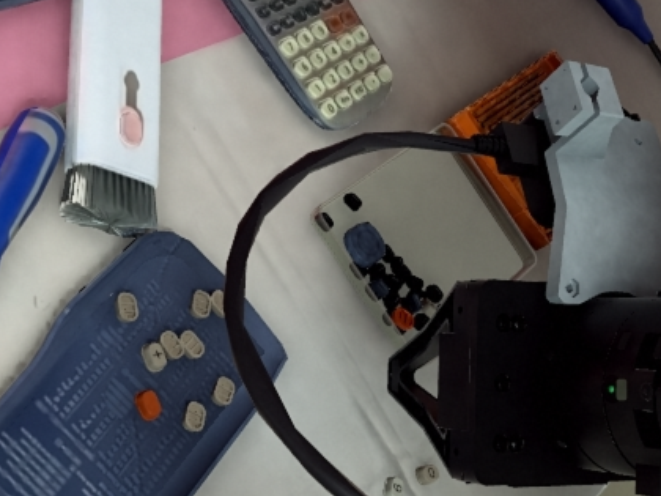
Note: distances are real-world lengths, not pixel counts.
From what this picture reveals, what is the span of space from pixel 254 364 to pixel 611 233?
16.6 cm

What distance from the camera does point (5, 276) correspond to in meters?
0.484

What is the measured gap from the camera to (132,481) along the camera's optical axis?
0.481 metres

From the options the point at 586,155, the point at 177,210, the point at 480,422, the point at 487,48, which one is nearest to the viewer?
the point at 480,422

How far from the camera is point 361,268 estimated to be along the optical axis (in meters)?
0.599

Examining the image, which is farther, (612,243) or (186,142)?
(186,142)

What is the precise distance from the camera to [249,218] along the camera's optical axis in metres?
0.351

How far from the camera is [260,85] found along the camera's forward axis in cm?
61.6

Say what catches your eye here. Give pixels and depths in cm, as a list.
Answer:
- grey calculator (282, 16): 63.0 cm
- blue screwdriver (19, 194): 48.1 cm
- white cleaning brush (109, 48): 52.4 cm

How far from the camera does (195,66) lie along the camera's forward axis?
59.3 centimetres

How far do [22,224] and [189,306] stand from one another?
0.080m

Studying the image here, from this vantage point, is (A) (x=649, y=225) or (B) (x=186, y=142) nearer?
(A) (x=649, y=225)

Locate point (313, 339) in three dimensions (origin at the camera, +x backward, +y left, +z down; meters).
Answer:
(-0.572, 0.007, 0.040)

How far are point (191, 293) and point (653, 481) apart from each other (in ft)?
0.716

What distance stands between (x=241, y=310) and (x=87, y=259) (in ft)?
0.665

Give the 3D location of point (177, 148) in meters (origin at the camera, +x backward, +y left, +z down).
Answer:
(-0.565, 0.066, -0.043)

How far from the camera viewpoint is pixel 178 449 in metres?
0.499

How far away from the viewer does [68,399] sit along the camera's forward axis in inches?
18.79
